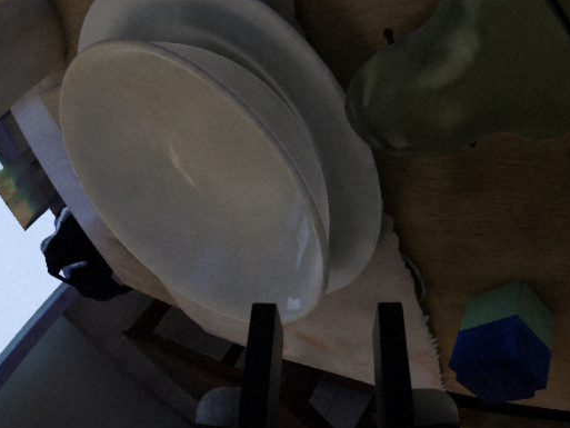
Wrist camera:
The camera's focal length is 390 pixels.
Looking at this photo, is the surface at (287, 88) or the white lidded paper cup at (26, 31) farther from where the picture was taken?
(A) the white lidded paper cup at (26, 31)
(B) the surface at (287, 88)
A

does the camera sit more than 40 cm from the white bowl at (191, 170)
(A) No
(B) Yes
A

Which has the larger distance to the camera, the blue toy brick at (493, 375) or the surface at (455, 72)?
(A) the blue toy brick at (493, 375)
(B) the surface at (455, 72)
A

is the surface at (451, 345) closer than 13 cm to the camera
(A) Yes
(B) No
B

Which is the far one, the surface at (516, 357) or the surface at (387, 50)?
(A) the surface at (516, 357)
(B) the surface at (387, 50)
A

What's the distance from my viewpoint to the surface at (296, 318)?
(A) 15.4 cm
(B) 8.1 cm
A

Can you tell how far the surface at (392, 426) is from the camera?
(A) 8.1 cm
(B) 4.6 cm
A

